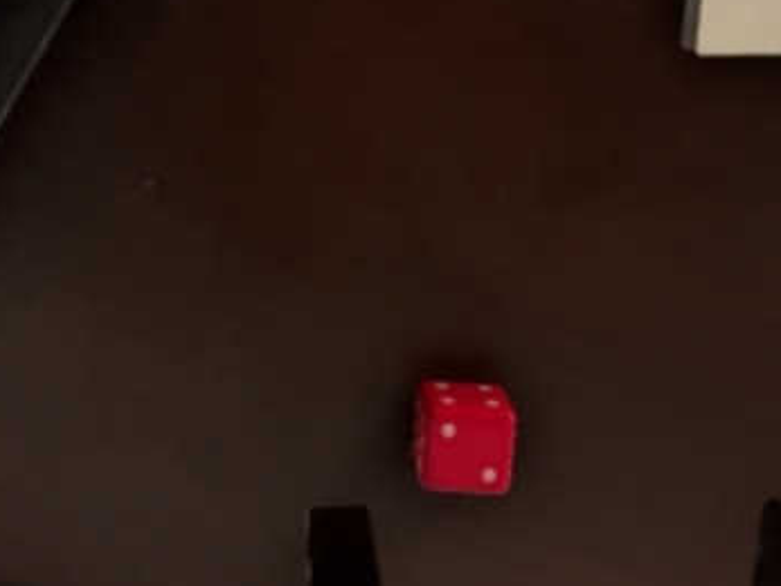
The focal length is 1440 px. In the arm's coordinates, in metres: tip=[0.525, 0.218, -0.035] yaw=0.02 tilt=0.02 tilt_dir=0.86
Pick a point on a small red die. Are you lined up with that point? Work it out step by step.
Small red die: at (478, 445)
Spot straight below the gripper: (477, 412)
Offset right in the image: about 0.001 m
Offset up in the image: about -0.005 m
Image right, in the arm's axes = (cos(yaw), sin(yaw)) = (cos(0.02), sin(0.02)) = (1.000, 0.020)
Image up, in the arm's axes = (-sin(yaw), cos(yaw)) = (-0.020, 1.000)
Move = offset right * image right + offset up * image up = 0.001 * (1.000, 0.020) + (-0.005) * (-0.020, 1.000) = (0.001, -0.005) m
Target = tip + move = (0.525, 0.218) + (0.001, -0.005) = (0.526, 0.213) m
Length of the move = sqrt(0.001^2 + (-0.005)^2) = 0.005 m
Lined up (within 0.02 m)? 0.005 < 0.02, so yes
